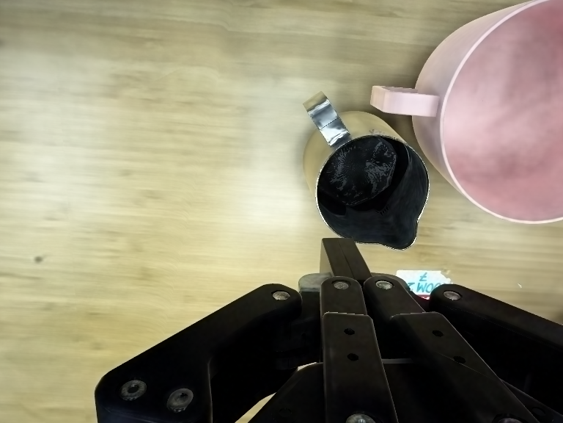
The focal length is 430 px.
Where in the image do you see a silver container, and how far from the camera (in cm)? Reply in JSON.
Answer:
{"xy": [354, 147], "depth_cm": 32.4}

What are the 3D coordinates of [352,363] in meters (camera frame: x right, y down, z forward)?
(0.014, 0.030, 0.085)

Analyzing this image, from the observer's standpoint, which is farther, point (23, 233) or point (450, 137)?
point (23, 233)

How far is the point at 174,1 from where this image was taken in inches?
11.62

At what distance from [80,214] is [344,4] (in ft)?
0.843

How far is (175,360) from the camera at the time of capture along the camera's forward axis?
0.298 feet

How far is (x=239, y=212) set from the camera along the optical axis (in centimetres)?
34.8

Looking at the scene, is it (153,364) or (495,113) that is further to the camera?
(495,113)

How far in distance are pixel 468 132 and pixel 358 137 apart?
0.418ft

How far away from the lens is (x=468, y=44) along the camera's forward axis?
231 mm

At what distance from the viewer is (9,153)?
1.083 feet

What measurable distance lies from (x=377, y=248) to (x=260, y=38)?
0.621ft

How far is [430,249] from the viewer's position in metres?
0.360

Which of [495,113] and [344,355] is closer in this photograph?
[344,355]

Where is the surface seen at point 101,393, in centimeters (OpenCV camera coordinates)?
(-3.4, 3.4, 8.2)

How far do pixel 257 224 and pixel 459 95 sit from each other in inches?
7.14

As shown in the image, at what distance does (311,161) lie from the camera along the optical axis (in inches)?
11.15

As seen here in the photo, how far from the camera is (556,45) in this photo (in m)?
0.294
